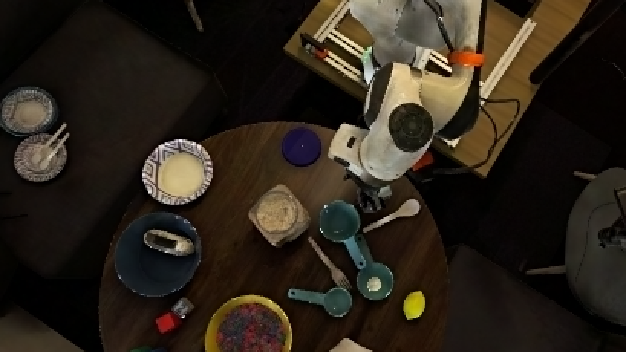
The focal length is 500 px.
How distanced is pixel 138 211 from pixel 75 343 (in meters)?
1.402

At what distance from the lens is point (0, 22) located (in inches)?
74.45

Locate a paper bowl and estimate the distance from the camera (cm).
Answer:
(25, 170), 186.5 cm

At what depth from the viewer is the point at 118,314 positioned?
1149 millimetres

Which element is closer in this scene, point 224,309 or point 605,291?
point 224,309

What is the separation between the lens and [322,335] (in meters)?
1.122

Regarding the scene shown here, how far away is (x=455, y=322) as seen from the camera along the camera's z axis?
5.875ft

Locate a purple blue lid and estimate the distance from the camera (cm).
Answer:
(293,144), 119.6 cm

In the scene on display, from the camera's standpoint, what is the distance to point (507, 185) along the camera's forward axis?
7.385 ft

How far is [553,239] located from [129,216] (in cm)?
182.3

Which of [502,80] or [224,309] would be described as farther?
[502,80]

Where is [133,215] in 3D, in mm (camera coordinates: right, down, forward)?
(-395, 87, 1192)

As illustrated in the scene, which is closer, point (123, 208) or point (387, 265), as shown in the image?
point (387, 265)

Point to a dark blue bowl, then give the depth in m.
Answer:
(169, 270), 1.162 m

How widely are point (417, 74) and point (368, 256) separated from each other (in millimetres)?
499

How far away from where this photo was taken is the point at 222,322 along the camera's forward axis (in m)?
1.102

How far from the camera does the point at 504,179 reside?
88.88 inches

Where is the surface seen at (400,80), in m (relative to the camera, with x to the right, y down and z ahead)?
(0.134, -0.146, 0.751)

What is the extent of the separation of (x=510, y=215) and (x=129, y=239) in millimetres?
1693

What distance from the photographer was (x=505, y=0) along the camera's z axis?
1.498m
